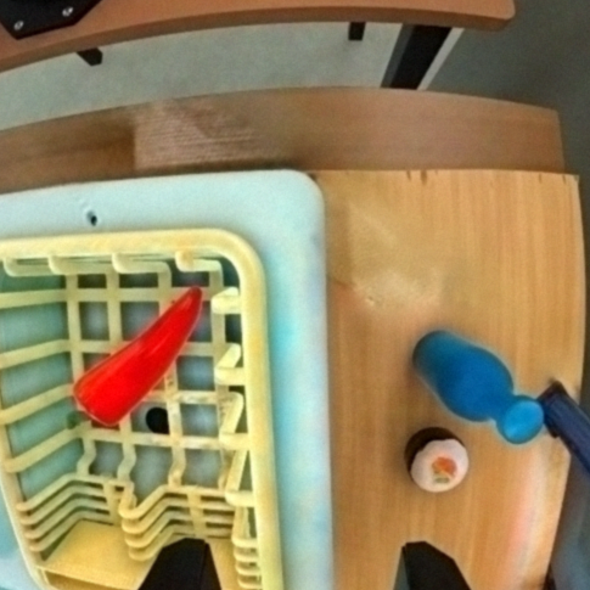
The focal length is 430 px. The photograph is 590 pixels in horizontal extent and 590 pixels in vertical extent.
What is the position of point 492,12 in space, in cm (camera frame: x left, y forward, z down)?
(-13.8, 23.5, -20.0)

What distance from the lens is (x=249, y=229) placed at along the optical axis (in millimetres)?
150

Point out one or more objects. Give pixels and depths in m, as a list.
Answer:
- yellow dish rack (114, 555): 0.176 m
- blue bottle (466, 385): 0.157 m
- red pepper (105, 392): 0.176 m

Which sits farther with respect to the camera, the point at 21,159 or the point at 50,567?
the point at 21,159

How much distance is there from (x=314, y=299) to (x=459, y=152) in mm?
152

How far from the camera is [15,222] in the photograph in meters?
0.155

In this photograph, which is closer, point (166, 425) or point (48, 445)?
point (48, 445)

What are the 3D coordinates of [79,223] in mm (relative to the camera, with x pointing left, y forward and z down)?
(85, 153, -27)

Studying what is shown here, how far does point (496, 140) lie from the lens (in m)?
0.233

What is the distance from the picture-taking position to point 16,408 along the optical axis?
163 mm

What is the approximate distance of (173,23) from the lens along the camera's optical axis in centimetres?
25.4

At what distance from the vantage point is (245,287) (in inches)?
5.64

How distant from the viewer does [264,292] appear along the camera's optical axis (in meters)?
0.147

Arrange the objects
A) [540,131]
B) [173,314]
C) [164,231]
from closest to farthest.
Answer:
[164,231], [173,314], [540,131]

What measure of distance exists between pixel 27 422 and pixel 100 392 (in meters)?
0.047

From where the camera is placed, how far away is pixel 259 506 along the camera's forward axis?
0.149 m

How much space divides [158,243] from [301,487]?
105 millimetres

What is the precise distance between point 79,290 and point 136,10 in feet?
0.680
